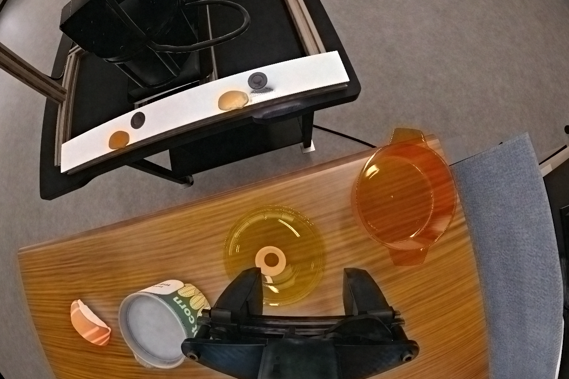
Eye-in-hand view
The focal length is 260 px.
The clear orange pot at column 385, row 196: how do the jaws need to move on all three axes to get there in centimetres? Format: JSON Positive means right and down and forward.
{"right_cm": 7.2, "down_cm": -4.3, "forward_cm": 7.0}
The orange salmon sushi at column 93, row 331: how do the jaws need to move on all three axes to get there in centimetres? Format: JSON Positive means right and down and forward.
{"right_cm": -22.3, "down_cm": 10.4, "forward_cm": 0.8}
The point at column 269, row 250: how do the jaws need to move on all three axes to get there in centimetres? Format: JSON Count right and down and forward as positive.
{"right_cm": -2.5, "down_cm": -0.9, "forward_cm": 3.7}
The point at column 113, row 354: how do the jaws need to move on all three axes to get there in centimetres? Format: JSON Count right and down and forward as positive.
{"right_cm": -21.7, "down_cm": 14.3, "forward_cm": 1.7}
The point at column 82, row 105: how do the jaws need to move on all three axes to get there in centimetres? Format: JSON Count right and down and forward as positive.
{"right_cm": -34.1, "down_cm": -15.5, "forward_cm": 14.5}
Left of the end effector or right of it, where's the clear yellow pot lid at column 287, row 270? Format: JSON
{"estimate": "left"}
